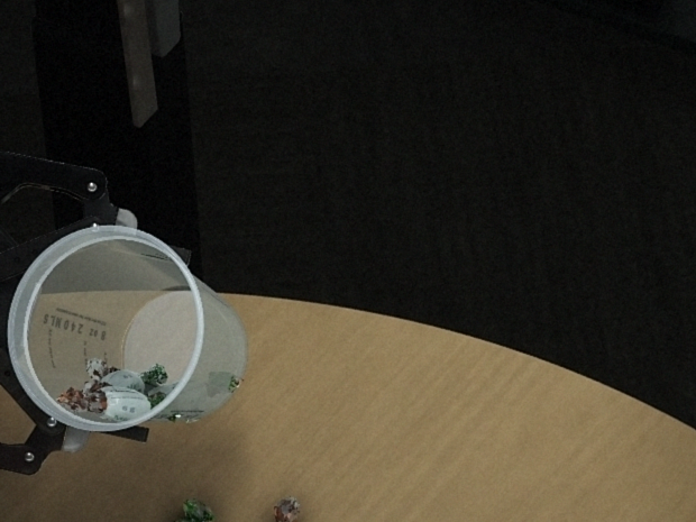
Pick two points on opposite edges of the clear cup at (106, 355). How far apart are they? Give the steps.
Actual size ≈ 9.0 cm
Edge pixels: (50, 415), (188, 270)
Size in the image = √((188 - 50)² + (415 - 270)²) = 200 px
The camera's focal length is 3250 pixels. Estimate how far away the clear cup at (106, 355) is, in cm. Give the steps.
Depth = focal length · actual size / size in the image = 3250 · 9.0 / 200 = 146.2 cm
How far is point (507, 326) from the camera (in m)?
2.662
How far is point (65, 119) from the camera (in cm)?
200.8
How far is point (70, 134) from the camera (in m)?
2.015
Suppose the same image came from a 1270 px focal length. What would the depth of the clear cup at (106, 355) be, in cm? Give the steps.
Depth = focal length · actual size / size in the image = 1270 · 9.0 / 200 = 57.1 cm
